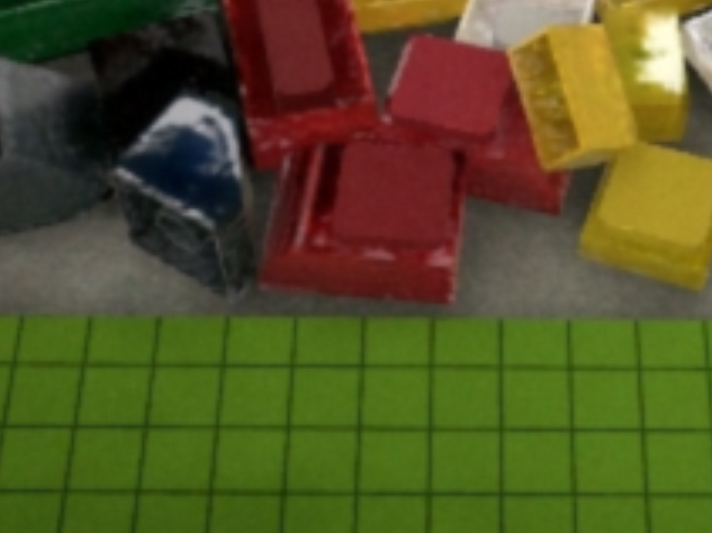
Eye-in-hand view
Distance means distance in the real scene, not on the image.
* **straight-line distance point (x=187, y=102) to point (x=264, y=335):** 5.8 cm
* **depth to point (x=453, y=470):** 34.5 cm
* **camera-to-point (x=511, y=156) distance:** 37.7 cm
